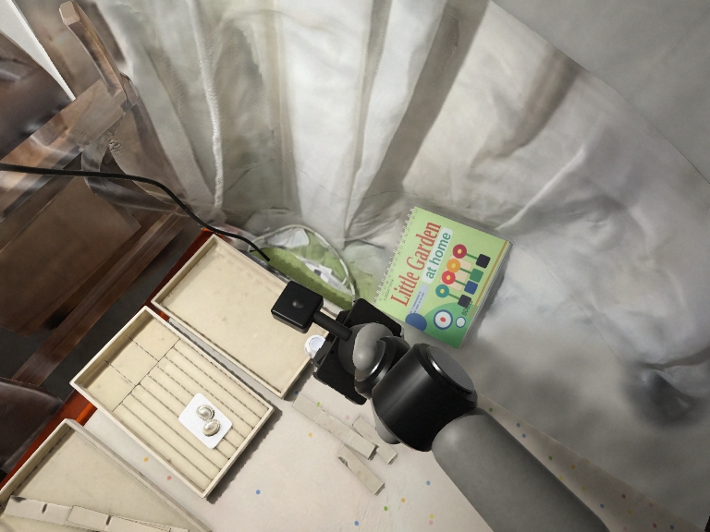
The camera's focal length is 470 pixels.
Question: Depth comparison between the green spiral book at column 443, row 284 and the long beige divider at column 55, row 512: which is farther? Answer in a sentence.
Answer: The green spiral book is further away.

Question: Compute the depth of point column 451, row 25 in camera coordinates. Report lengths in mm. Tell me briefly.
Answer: Roughly 464 mm.

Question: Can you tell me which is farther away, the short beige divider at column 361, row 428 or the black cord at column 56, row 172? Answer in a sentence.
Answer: The short beige divider sits farther back.

